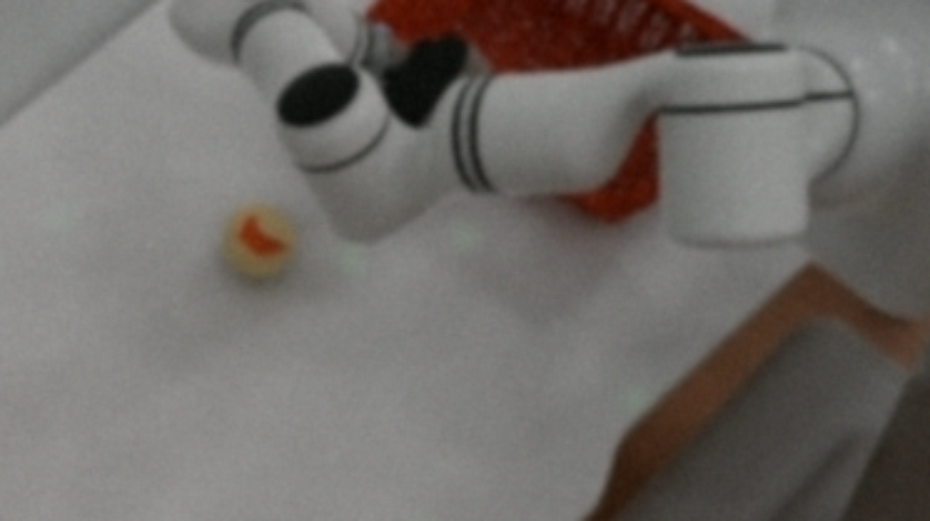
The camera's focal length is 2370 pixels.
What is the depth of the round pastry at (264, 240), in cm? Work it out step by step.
True span: about 5.9 cm
Opposite edges: (221, 240), (296, 240)
Apparent span = 296 - 221 = 75 px
Distance from the camera = focal length * true span / apparent span = 2370 * 5.9 / 75 = 186.4 cm
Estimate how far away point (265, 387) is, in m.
1.89
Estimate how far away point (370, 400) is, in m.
1.88
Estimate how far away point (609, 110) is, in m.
1.35
